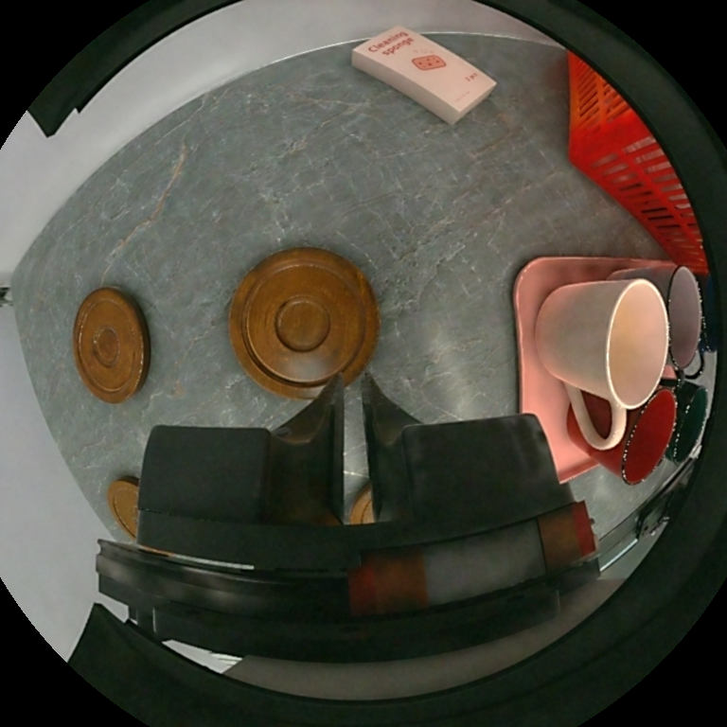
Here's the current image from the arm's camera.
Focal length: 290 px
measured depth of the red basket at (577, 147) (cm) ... 17
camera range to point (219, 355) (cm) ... 21
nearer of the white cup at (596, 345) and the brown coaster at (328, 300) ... white cup
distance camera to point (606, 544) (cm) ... 29
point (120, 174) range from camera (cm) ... 17
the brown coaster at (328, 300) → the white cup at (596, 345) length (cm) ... 18
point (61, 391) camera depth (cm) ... 21
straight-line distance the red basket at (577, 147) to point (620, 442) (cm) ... 27
